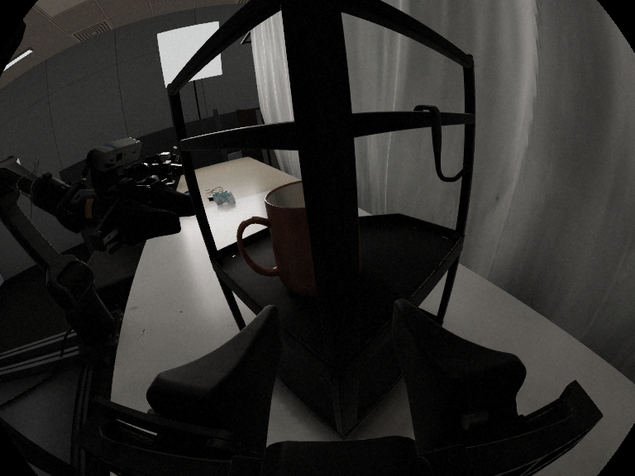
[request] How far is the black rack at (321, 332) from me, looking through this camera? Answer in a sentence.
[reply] The depth is 192 mm.
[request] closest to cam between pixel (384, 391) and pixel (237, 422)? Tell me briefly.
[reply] Pixel (237, 422).
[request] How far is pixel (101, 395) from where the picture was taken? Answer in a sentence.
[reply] It's about 871 mm away.
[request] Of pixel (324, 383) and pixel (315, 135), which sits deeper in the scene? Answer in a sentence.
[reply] I think pixel (324, 383).
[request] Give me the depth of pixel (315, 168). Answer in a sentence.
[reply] The camera is 88 mm from pixel (315, 168).
